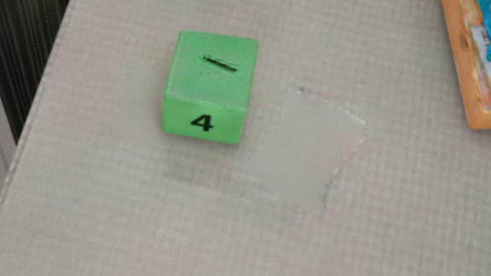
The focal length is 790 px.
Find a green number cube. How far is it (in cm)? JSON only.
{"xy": [197, 71], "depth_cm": 68.7}
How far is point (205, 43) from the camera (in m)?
0.70
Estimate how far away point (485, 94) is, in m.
0.72
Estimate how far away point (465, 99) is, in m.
0.75
